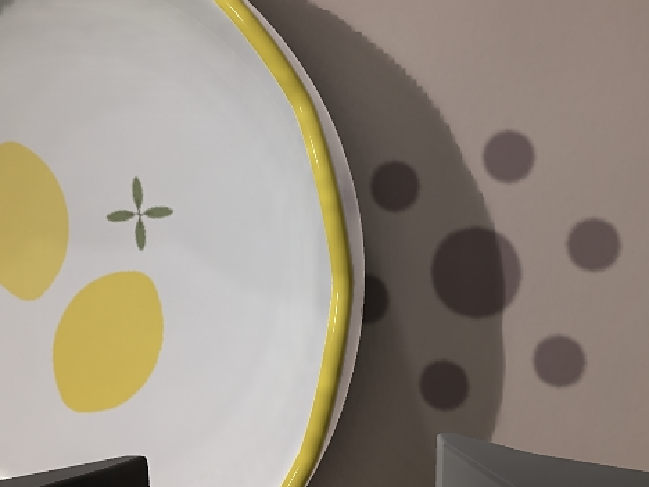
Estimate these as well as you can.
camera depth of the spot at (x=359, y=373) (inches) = 9.2
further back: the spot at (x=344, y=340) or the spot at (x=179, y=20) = spot at (x=179, y=20)
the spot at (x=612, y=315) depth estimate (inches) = 8.5
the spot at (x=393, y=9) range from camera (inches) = 8.9
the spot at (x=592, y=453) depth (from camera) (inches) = 8.6
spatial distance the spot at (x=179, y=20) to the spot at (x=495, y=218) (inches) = 3.0
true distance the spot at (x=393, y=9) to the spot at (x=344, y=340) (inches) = 2.9
